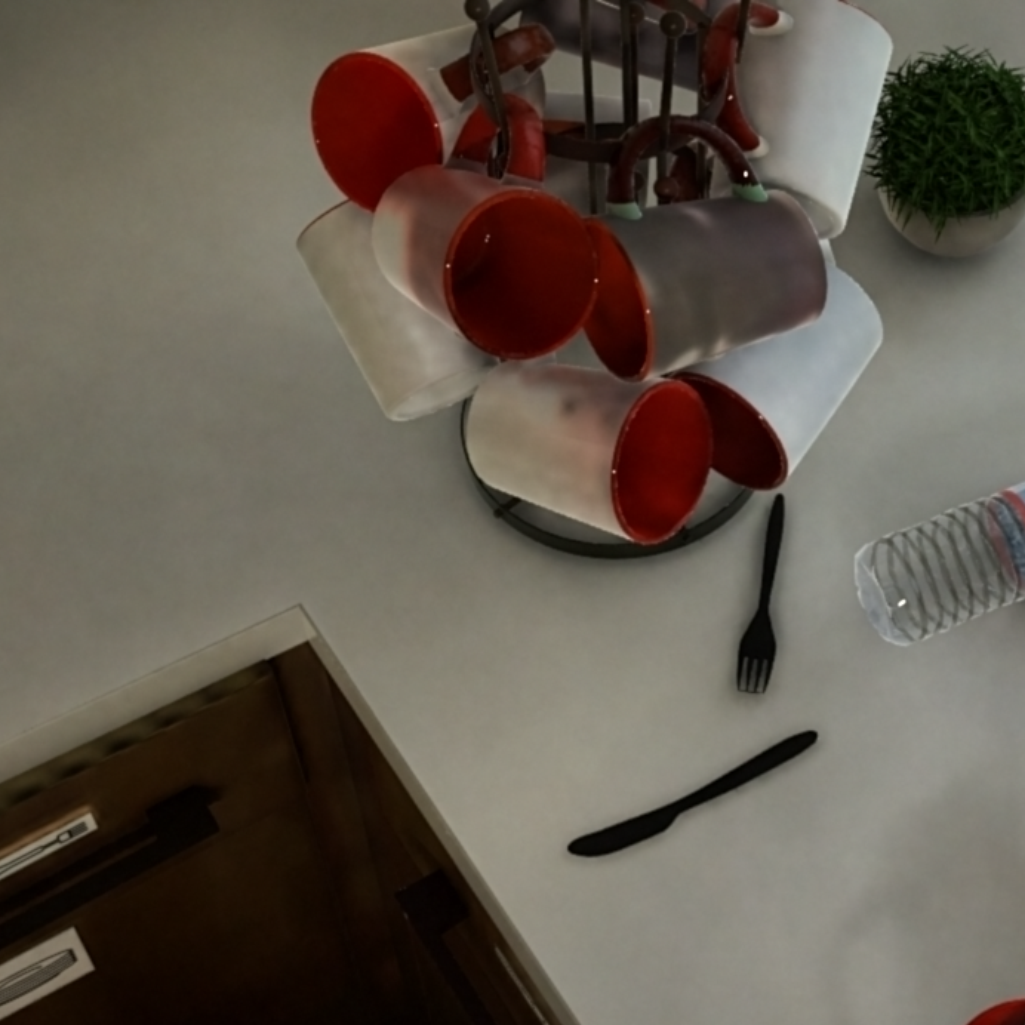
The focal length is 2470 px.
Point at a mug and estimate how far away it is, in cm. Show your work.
Position in the image: (550, 433)
Edge pixels: (472, 399), (707, 477)
Size in pixels = √((707 - 472)² + (477 - 399)²) = 248 px
Real size ≈ 13.5 cm
Depth = focal length · real size / size in pixels = 2470 · 13.5 / 248 = 134.5 cm
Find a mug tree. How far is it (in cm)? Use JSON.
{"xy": [568, 150], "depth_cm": 122.3}
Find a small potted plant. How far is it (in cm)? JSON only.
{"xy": [930, 185], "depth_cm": 152.2}
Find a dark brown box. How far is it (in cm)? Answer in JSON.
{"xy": [80, 850], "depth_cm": 150.8}
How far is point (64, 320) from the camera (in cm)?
156.7
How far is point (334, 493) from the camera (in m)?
1.502
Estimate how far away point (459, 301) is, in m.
1.302
